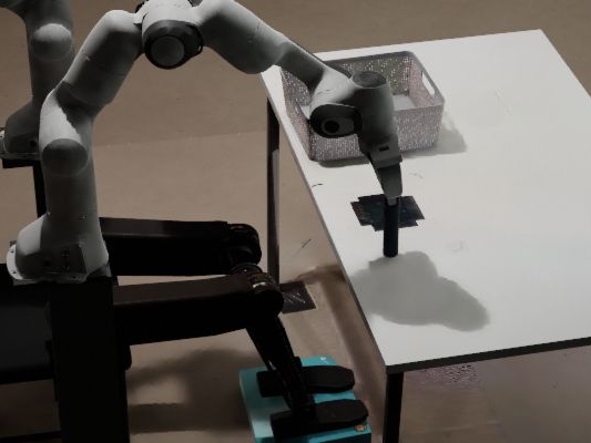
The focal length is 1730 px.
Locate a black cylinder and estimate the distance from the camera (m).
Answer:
[393, 241], 3.838 m

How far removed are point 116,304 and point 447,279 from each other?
0.782 m

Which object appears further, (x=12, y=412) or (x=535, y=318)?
(x=12, y=412)

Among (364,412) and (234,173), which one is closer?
(364,412)

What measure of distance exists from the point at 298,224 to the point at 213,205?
285 millimetres

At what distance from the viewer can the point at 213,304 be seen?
13.420 feet

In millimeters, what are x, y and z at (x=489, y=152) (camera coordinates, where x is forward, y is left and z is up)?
(4235, -475, 170)

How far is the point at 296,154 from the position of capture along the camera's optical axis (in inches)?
166.23

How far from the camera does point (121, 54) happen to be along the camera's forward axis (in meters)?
3.511

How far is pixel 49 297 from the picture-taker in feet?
12.485

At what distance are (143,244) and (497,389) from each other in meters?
1.074

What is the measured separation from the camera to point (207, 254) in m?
4.313

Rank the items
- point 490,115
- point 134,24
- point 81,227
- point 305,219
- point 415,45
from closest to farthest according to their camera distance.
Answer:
point 134,24
point 81,227
point 490,115
point 415,45
point 305,219

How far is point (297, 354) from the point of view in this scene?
15.698 feet

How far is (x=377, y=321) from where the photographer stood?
144.56 inches

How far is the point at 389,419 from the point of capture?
3751 millimetres

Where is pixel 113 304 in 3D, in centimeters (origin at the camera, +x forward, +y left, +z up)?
(401.7, 42.2, -19.2)

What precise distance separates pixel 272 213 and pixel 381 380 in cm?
56.9
